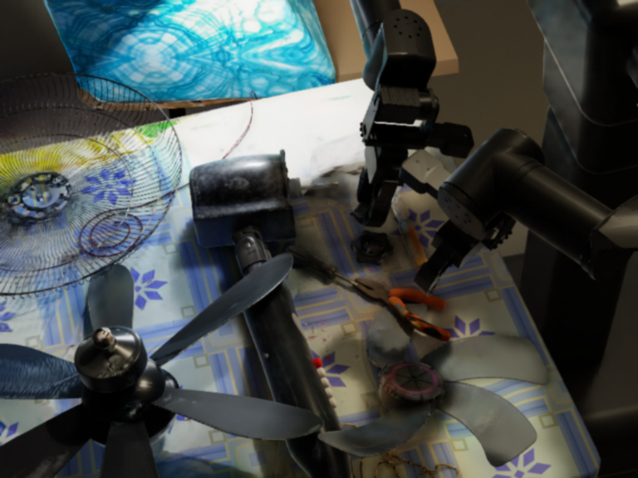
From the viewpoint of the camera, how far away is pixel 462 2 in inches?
138.02

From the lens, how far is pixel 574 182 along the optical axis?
6.434 feet

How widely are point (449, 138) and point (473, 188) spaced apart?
381 millimetres

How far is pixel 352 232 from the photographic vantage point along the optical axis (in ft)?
6.61

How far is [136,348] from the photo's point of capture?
65.23 inches

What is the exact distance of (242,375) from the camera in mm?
1834

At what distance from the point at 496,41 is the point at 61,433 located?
2.09m

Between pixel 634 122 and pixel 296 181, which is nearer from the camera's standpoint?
pixel 634 122

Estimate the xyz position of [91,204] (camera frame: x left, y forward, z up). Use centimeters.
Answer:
(38.8, 207.1, 5.9)

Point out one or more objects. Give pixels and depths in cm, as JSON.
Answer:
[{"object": "dark grey screwdriver", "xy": [307, 262], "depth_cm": 195.0}, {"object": "orange handled pliers", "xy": [379, 292], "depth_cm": 191.5}, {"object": "black fan motor", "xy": [256, 183], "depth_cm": 192.7}, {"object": "black plastic lock nut", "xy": [370, 258], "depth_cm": 196.2}, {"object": "grey fan blade", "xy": [414, 391], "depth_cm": 174.3}, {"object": "dark fan blades", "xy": [143, 402], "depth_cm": 167.7}]

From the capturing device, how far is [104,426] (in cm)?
170.5

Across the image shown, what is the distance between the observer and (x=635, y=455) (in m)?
2.35

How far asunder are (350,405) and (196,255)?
0.39 m

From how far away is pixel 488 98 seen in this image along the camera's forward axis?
10.654ft

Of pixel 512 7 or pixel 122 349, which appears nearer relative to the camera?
pixel 122 349

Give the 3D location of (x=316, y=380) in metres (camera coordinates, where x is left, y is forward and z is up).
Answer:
(0.003, 1.724, -0.202)

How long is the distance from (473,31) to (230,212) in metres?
1.70

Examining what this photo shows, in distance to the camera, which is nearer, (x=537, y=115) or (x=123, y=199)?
(x=123, y=199)
